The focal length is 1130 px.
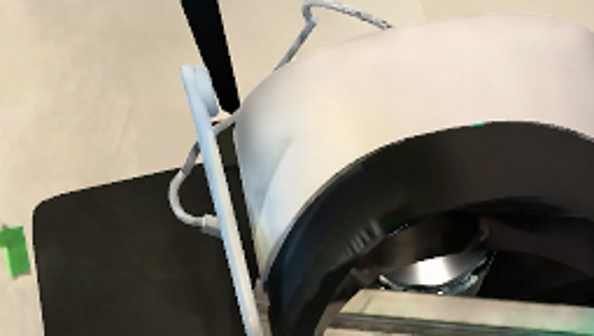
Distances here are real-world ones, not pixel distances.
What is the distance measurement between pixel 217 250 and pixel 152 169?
87.3cm

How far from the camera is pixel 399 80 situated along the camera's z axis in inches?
21.03

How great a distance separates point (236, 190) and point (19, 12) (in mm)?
1076

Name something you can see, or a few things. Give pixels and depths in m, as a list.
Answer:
- headset (522, 110): 0.529 m

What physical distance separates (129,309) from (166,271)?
30mm

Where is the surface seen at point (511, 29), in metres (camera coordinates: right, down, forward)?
(0.103, -0.067, 0.544)

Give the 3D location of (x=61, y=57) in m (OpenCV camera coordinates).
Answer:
(-0.338, -0.159, 1.622)

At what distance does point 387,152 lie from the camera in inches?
20.59

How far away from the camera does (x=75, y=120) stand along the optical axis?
156.7 centimetres

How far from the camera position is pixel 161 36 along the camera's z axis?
1635mm

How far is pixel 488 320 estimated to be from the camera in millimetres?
581

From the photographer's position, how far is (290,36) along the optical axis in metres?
1.628

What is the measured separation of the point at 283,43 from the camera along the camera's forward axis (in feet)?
5.322

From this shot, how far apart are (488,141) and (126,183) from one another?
0.837ft

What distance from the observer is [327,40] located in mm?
1622
